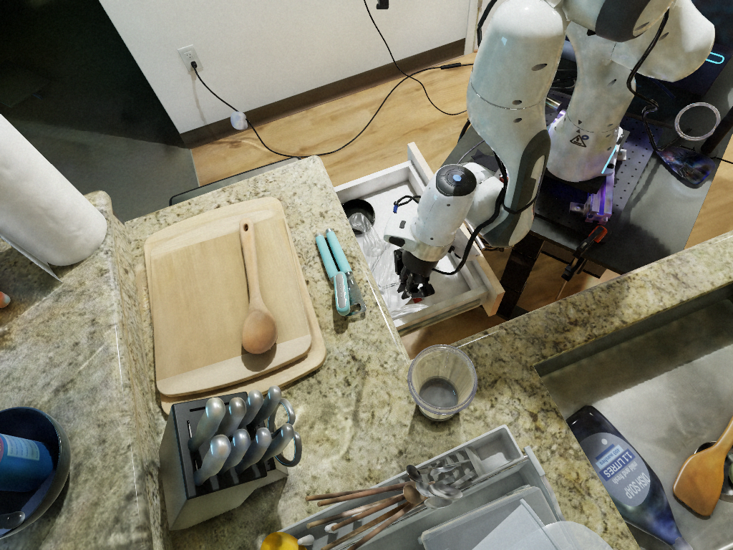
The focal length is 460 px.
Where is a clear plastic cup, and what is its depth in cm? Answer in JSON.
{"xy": [433, 388], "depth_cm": 81.8}
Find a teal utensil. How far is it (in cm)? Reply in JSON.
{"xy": [347, 298], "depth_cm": 87.0}
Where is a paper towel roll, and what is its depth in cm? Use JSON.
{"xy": [48, 213], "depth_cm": 78.0}
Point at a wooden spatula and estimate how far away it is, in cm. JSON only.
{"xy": [699, 466], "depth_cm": 85.8}
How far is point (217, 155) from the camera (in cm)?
231.3
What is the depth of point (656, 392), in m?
0.932
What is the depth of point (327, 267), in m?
0.935
